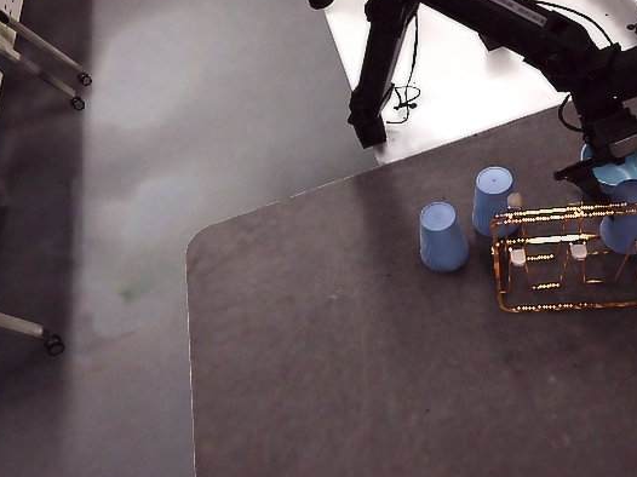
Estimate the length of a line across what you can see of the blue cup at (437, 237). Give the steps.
True size ≈ 7.4 cm
Edges: (420, 237), (464, 237)
Apparent size = 464 - 420 = 44 px
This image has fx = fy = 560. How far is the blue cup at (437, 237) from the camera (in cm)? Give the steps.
Distance = focal length * true size / apparent size = 560 * 7.4 / 44 = 94.2 cm
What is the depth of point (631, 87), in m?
0.699
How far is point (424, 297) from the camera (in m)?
0.940
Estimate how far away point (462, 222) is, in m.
1.004
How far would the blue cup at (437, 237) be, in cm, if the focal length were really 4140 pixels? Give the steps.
Distance = focal length * true size / apparent size = 4140 * 7.4 / 44 = 696.3 cm
